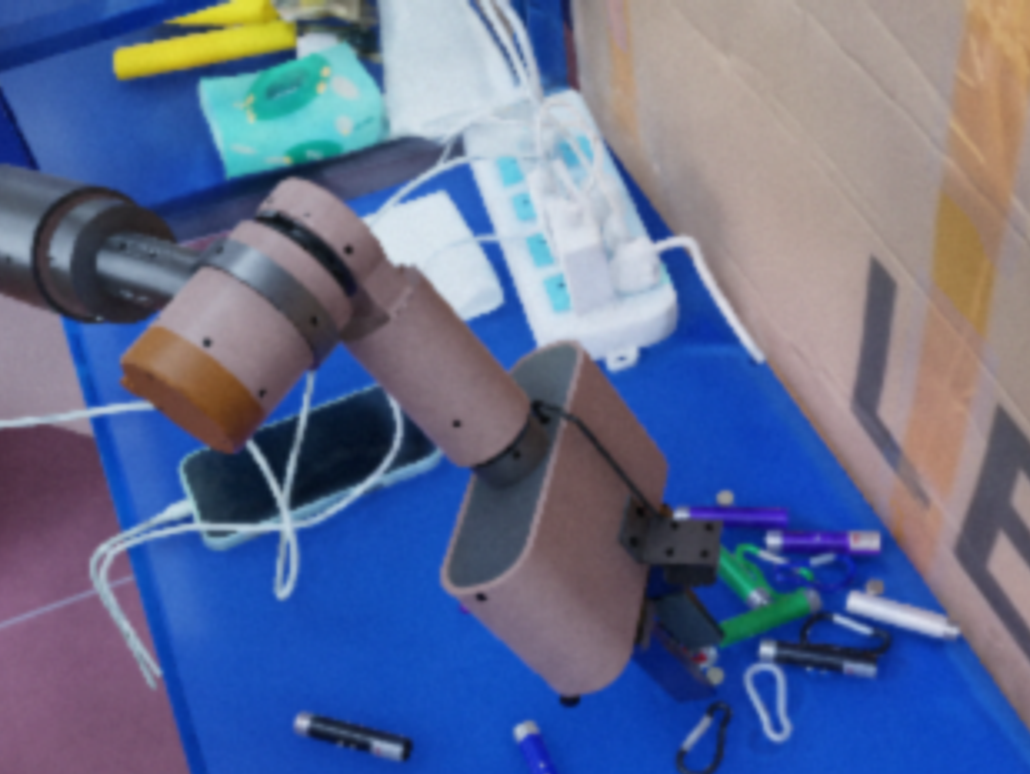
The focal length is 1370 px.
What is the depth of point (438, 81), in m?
1.004
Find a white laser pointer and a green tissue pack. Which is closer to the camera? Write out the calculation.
White laser pointer: at (885, 612), depth ≈ 73.9 cm
Green tissue pack: at (301, 131), depth ≈ 100.0 cm
Compare the depths: 73.9 < 100.0
Closer: white laser pointer
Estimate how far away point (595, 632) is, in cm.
58.4
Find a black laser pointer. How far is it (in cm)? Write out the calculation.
Location: (371, 745)
Edge pixels: (296, 722), (409, 750)
Span in the image = √((409 - 296)² + (750 - 722)²) = 116 px
Actual span ≈ 6.2 cm
Depth = focal length · actual span / span in the image = 1370 · 6.2 / 116 = 73.2 cm
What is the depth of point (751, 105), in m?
0.757
